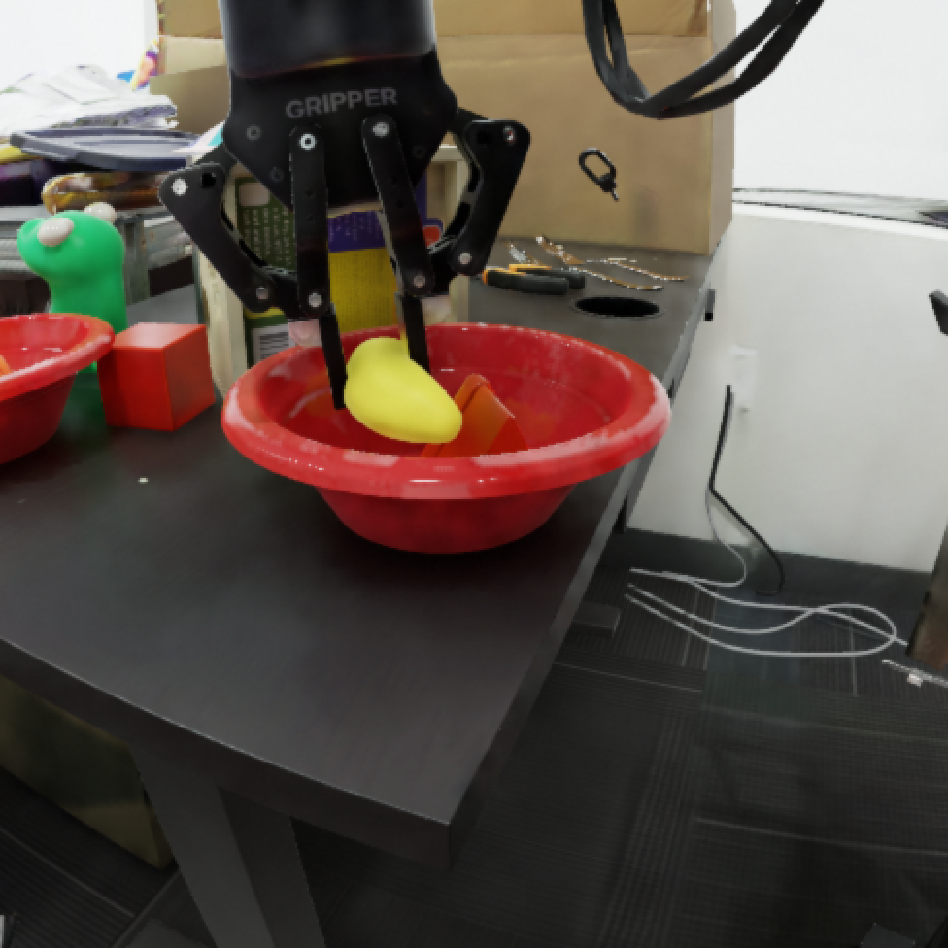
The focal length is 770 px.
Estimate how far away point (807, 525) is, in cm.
142.6
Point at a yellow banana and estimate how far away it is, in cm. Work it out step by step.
Location: (387, 395)
Edges: (367, 426), (427, 373)
Size in pixels = √((427 - 367)² + (426 - 373)²) = 80 px
True size ≈ 2.8 cm
Depth = focal length × true size / size in pixels = 770 × 2.8 / 80 = 26.9 cm
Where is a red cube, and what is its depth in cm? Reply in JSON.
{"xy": [154, 372], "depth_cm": 37.5}
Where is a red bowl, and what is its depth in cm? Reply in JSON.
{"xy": [14, 401], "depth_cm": 32.5}
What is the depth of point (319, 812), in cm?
18.3
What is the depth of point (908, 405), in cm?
127.3
